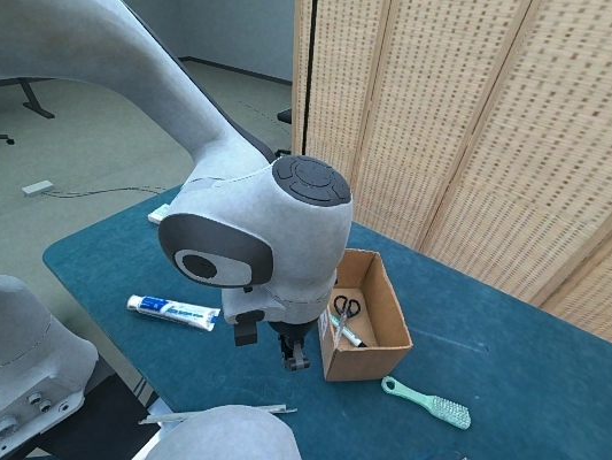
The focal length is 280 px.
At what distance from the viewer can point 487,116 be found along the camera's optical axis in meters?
1.07

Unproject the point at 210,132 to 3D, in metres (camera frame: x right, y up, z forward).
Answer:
(-0.101, 0.103, 0.303)

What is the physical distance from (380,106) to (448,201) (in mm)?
563

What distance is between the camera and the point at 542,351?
64.6 cm

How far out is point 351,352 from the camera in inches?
19.16

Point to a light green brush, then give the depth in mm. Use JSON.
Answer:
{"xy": [450, 412], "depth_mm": 517}

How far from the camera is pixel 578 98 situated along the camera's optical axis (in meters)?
0.88

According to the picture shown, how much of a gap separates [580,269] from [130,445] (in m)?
1.50

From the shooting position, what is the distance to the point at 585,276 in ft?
3.36

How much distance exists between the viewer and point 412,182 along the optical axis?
4.655 ft

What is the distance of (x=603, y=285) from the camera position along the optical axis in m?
1.01

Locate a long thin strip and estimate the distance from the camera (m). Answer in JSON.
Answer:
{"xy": [172, 415], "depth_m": 0.496}

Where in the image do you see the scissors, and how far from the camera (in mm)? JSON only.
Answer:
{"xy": [341, 322], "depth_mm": 642}

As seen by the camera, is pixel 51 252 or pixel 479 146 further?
pixel 479 146

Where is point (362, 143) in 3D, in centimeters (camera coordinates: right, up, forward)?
(30.4, 47.0, 154.2)

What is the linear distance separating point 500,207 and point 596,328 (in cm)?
59.0

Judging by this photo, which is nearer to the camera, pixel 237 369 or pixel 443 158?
pixel 237 369

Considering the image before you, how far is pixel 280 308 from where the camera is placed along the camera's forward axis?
0.998 feet

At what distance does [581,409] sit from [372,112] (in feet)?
4.27

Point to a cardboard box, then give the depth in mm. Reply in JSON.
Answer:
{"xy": [371, 296], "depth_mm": 675}

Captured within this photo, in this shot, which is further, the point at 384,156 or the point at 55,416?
the point at 384,156
